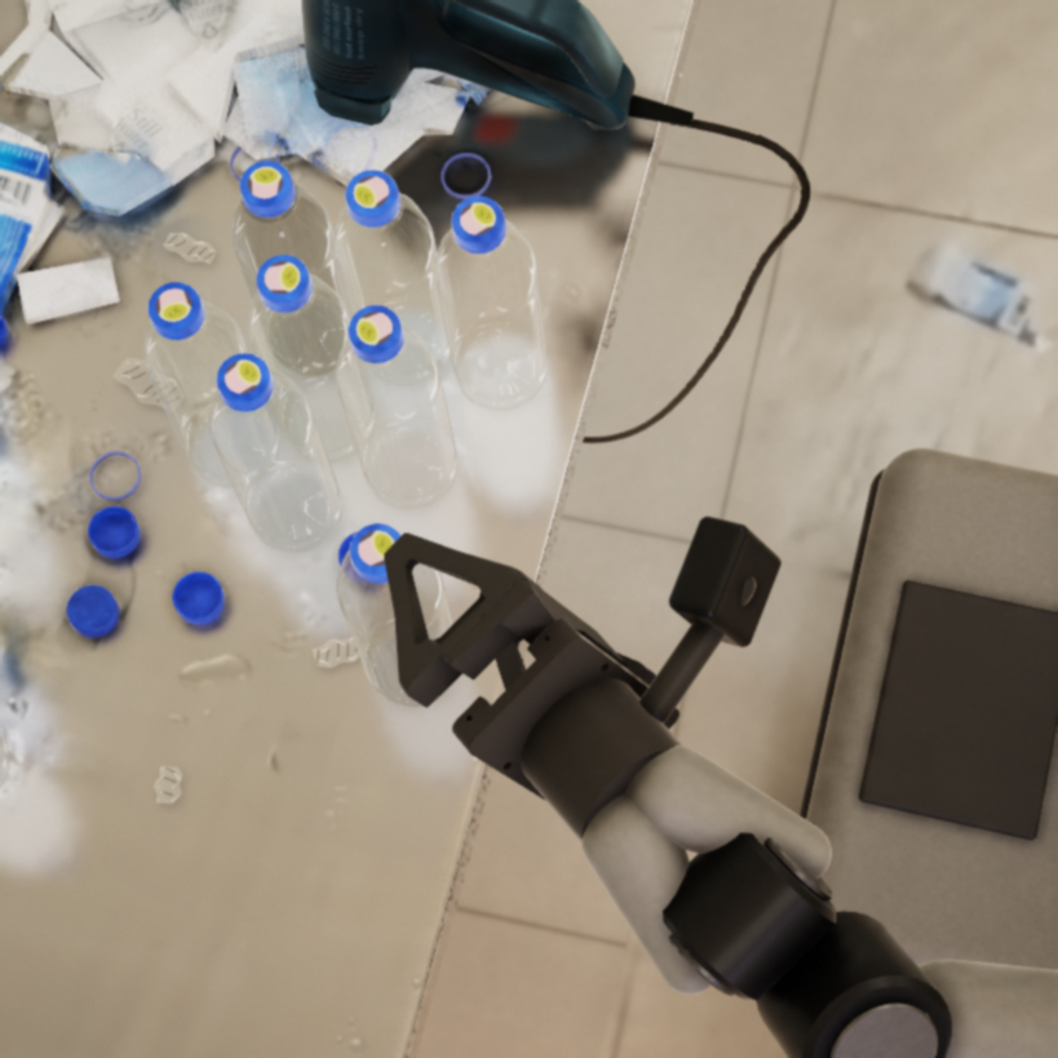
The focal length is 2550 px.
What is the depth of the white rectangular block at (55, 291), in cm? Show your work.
Actual size ≈ 5.9 cm
Opposite edges: (20, 299), (115, 280)
Size in pixels = √((115 - 20)² + (299 - 280)²) = 97 px
Distance from the camera = focal length · actual size / size in pixels = 2550 · 5.9 / 97 = 155.1 cm
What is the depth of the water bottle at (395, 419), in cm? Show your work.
Actual size ≈ 5.6 cm
Opposite edges: (350, 430), (447, 407)
Size in pixels = √((447 - 350)² + (430 - 407)²) = 100 px
Distance from the camera = focal length · actual size / size in pixels = 2550 · 5.6 / 100 = 142.8 cm
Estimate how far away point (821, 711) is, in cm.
226.2
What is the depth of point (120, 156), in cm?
158.0
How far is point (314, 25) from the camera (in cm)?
150.4
